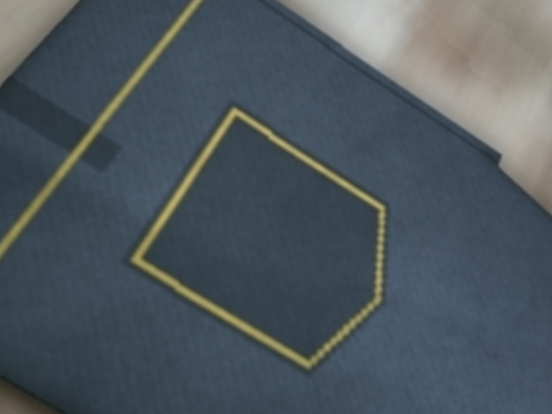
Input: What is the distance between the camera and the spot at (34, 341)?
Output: 5.3 inches.
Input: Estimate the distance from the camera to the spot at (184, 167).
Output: 6.3 inches.
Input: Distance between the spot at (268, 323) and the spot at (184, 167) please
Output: 2.2 inches.
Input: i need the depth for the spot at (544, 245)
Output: 7.7 inches.
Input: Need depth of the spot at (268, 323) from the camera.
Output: 6.1 inches.
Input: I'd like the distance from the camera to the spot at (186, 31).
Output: 6.8 inches.
